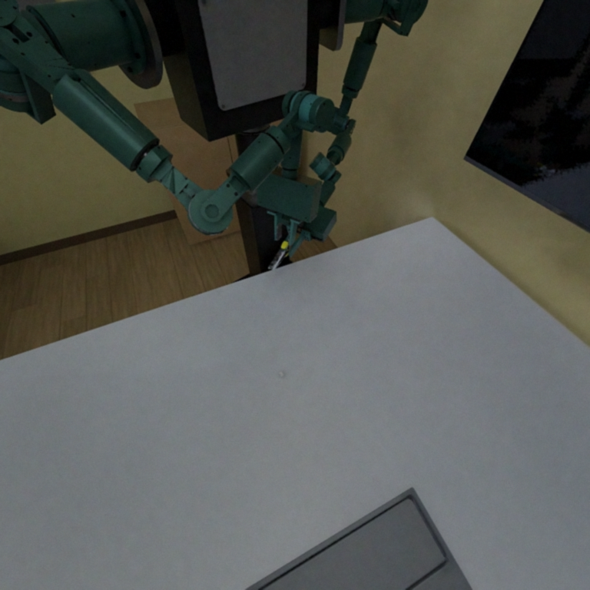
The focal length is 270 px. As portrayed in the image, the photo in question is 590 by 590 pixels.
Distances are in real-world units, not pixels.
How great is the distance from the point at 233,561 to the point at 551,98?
1149 millimetres

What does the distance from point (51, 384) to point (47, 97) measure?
2.308 feet

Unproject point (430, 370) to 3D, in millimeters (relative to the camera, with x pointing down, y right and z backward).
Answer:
(213, 382, -773)

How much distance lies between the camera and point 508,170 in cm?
69.2

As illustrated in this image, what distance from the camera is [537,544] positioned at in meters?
0.553

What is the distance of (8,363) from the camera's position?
794mm

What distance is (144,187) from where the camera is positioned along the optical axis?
209.2 centimetres

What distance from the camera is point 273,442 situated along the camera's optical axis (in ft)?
2.186

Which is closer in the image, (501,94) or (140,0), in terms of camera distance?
(140,0)

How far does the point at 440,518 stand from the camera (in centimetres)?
57.8

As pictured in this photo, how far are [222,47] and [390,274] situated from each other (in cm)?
78.1

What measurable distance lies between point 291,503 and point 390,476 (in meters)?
0.230

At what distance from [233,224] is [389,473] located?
191.6 centimetres

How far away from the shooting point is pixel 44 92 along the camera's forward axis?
42.4cm

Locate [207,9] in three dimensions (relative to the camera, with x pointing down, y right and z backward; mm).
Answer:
(-500, -154, -481)

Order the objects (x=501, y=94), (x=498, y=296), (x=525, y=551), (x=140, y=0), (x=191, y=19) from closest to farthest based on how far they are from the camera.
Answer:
1. (x=140, y=0)
2. (x=191, y=19)
3. (x=525, y=551)
4. (x=501, y=94)
5. (x=498, y=296)

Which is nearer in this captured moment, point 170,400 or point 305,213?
point 305,213

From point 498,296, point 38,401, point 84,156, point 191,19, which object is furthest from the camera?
point 84,156

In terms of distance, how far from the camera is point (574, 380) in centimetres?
75.3

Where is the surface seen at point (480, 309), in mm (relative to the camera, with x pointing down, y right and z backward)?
(49, 605, -895)

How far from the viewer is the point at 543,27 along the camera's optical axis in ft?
1.811

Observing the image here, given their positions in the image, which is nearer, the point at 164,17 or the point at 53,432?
the point at 164,17

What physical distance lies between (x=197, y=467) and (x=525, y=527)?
28.04 inches
